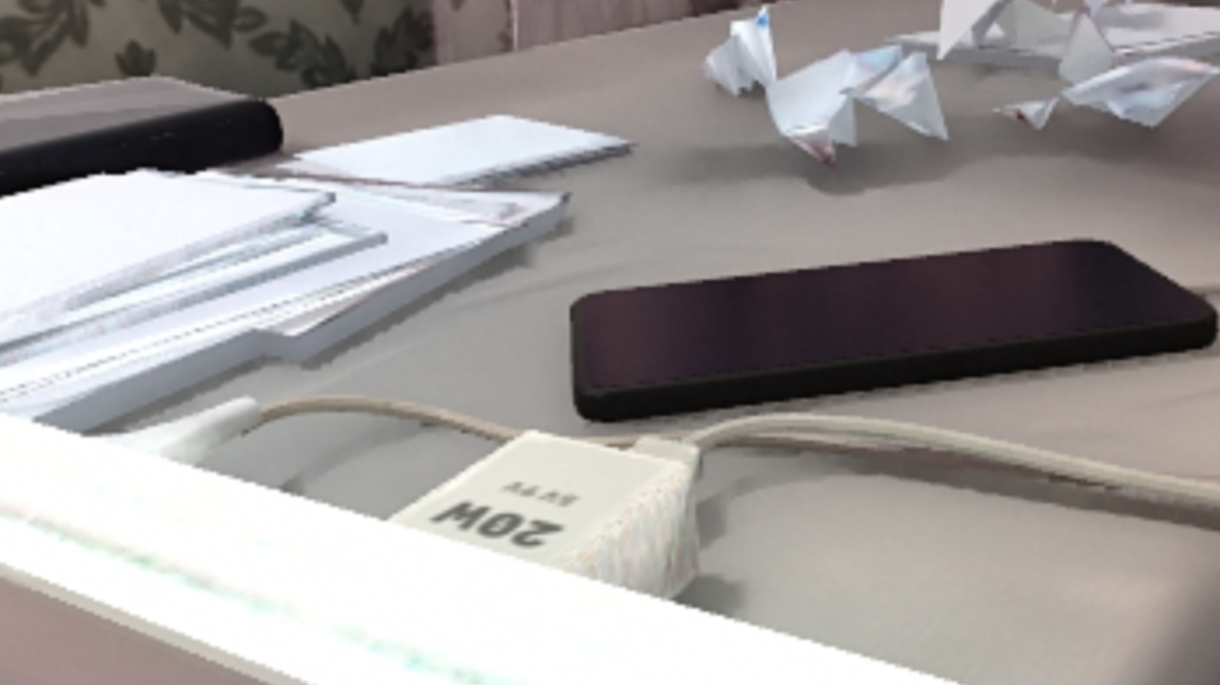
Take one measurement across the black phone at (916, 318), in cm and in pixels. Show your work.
Real span ≈ 14.9 cm
Edges: (569, 362), (1177, 286)
Apparent span = √((1177 − 569)² + (362 − 286)²) = 613 px
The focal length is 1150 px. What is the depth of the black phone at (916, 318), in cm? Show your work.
Depth = focal length × real span ÷ apparent span = 1150 × 14.9 ÷ 613 = 28.0 cm
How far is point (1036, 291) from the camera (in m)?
0.29
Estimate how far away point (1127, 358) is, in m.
0.26
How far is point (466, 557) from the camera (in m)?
0.12
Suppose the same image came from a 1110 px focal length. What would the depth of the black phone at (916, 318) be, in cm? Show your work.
Depth = focal length × real span ÷ apparent span = 1110 × 14.9 ÷ 613 = 27.0 cm
